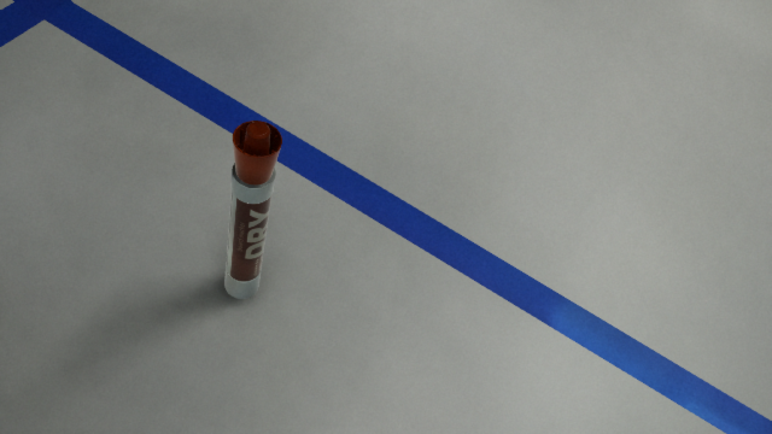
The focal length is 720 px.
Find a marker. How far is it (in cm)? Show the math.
Position in the image: (252, 241)
Edges: (228, 229), (266, 234)
Size in the image = √((266 − 228)² + (234 − 229)²) = 38 px
True size ≈ 1.7 cm
Depth = focal length × true size ÷ size in the image = 720 × 1.7 ÷ 38 = 32.2 cm
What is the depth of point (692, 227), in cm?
47.4
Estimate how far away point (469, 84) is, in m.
0.505
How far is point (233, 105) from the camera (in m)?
0.445
